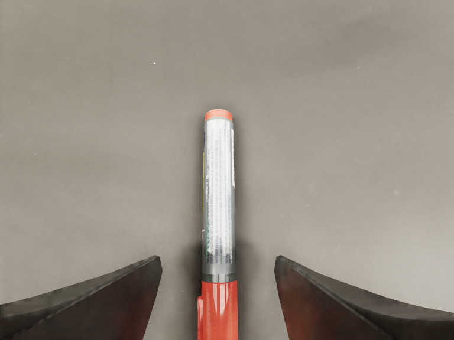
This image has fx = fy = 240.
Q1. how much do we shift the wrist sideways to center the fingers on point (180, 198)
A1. Around 23 mm left.

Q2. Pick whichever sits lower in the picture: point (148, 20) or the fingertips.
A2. In the picture, the fingertips appear lower than point (148, 20).

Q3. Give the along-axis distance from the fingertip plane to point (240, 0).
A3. Something like 151 mm.

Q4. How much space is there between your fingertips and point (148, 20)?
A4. Point (148, 20) is 174 mm away.

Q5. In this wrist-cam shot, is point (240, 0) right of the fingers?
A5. Yes

